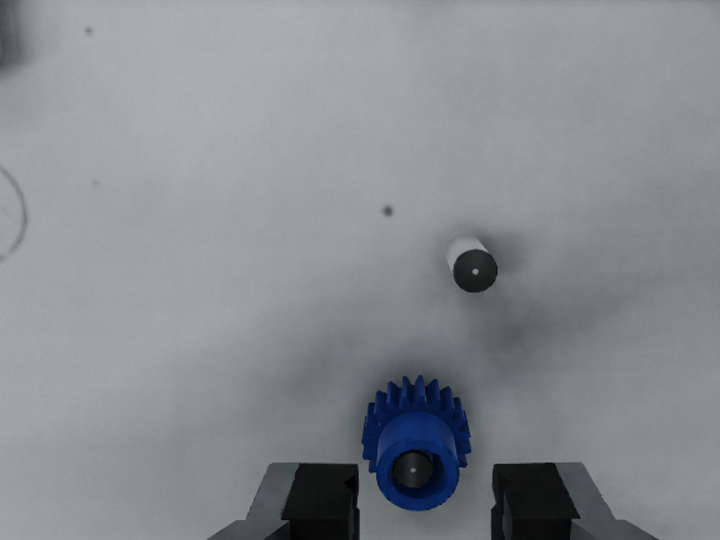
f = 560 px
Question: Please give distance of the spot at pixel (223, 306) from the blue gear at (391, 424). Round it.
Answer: 4cm.

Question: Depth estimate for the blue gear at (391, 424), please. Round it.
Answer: 11cm.

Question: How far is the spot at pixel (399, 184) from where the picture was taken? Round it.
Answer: 11cm.

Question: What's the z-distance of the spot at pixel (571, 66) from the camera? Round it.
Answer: 10cm.

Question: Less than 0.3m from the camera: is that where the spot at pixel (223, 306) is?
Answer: Yes.

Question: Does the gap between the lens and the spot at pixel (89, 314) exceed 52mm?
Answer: Yes.

